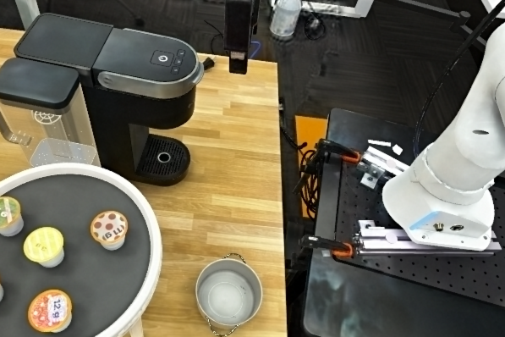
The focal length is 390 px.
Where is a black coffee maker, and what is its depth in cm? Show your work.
Pixel: (129, 66)
Opposite edges: (41, 14), (171, 128)
Apparent span = sqrt((171 - 41)^2 + (128 - 14)^2) = 173 px
Actual span ≈ 29.6 cm
Depth = focal length * actual span / apparent span = 390 * 29.6 / 173 = 66.7 cm
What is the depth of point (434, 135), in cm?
102.7
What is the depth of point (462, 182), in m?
0.656
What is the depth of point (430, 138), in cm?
102.0
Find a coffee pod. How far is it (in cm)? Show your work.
Pixel: (54, 309)
Opposite edges: (28, 311), (70, 311)
Apparent span = 70 - 28 = 42 px
Actual span ≈ 5.1 cm
Depth = focal length * actual span / apparent span = 390 * 5.1 / 42 = 47.4 cm
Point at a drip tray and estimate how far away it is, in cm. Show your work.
Pixel: (166, 157)
Opposite edges: (141, 157), (189, 166)
Apparent span = sqrt((189 - 141)^2 + (166 - 157)^2) = 49 px
Actual span ≈ 11.0 cm
Depth = focal length * actual span / apparent span = 390 * 11.0 / 49 = 87.6 cm
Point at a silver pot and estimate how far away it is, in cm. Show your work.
Pixel: (228, 284)
Opposite edges: (200, 312), (257, 274)
Apparent span = sqrt((257 - 200)^2 + (312 - 274)^2) = 69 px
Actual span ≈ 12.4 cm
Depth = focal length * actual span / apparent span = 390 * 12.4 / 69 = 70.1 cm
